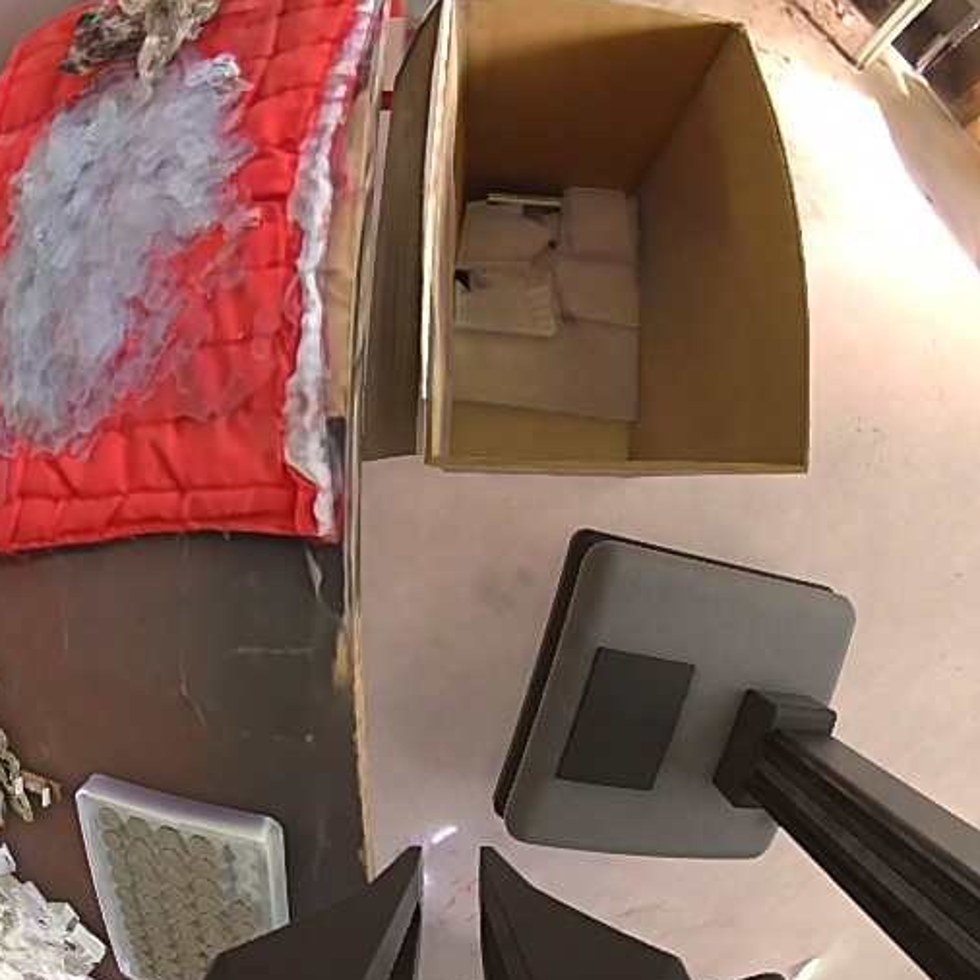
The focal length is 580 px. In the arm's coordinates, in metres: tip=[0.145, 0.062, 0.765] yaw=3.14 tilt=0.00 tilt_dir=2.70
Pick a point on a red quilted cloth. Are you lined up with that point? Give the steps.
Red quilted cloth: at (188, 454)
Where the gripper would land: (454, 542)
Error right in the image ≈ -0.098 m
Error up in the image ≈ 0.103 m
Image right, in the arm's axes = (cos(yaw), sin(yaw)) = (cos(3.14), sin(3.14)) = (-1.000, 0.002)
Image up, in the arm's axes = (-sin(yaw), cos(yaw)) = (-0.002, -1.000)
Move = error right * image right + error up * image up = -0.098 * (-1.000, 0.002) + 0.103 * (-0.002, -1.000) = (0.098, -0.103) m
Goal = tip + move = (0.145, 0.062) + (0.098, -0.103) = (0.243, -0.041) m
Length of the move = sqrt(0.098^2 + (-0.103)^2) = 0.142 m
Lined up (within 0.02 m)? 0.142 >= 0.02, so no
